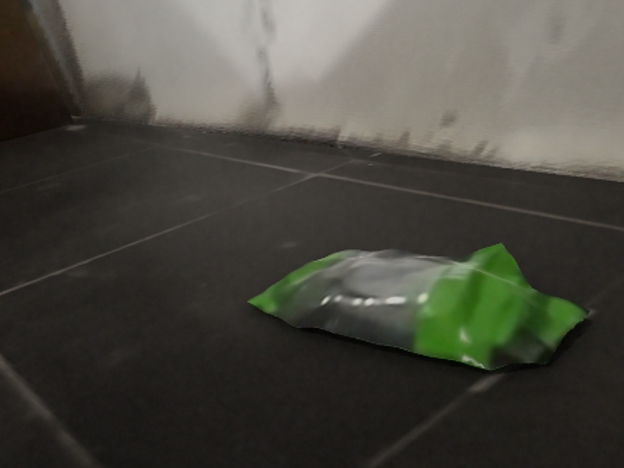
The green package seen at (512, 320) sits 359 millimeters from the camera.
In camera coordinates, the surface at (68, 124) has a depth of 1376 millimeters.
Seen from the camera, the surface at (14, 79) lies at a depth of 1335 millimeters.
Looking at the surface at (497, 348) and the surface at (348, 251), the one further back is the surface at (348, 251).
From the camera's viewpoint, the farther of the surface at (530, 334) and the surface at (275, 297) is the surface at (275, 297).
Along the camera's viewing axis, the surface at (56, 126) is 1362 millimeters out.
